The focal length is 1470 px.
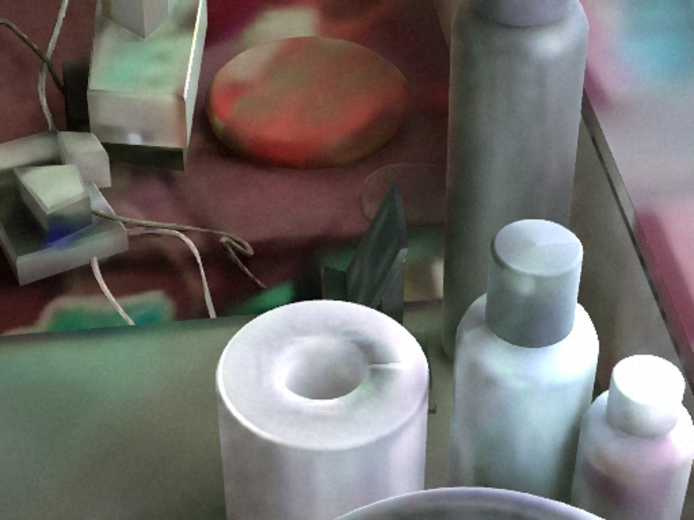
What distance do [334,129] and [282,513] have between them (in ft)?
1.803

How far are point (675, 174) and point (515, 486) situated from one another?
234 mm

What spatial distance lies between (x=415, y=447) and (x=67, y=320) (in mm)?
434

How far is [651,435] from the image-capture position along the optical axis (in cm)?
63.0

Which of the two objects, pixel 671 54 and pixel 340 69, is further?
pixel 340 69

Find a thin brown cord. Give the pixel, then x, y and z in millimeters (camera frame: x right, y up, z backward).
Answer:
(228, 243), at (-81, 12, -1008)

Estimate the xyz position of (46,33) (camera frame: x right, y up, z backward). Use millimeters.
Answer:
(-277, 210, -1362)

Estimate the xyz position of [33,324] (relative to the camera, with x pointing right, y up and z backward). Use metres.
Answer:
(-0.222, -0.046, -1.045)

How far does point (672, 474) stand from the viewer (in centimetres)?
63.6

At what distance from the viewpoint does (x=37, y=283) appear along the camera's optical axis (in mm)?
1078

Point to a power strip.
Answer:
(155, 77)

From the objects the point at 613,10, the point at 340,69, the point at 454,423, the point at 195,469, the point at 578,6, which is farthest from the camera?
the point at 340,69

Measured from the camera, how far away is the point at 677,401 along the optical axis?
623 millimetres

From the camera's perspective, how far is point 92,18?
4.539 feet

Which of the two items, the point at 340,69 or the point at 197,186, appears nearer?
the point at 197,186

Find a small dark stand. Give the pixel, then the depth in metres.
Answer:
(373,271), 0.803 metres

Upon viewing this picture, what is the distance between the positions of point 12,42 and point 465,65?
2.357 feet

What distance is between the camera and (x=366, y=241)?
82.9 cm

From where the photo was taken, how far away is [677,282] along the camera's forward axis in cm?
74.7

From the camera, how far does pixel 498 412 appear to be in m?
0.645
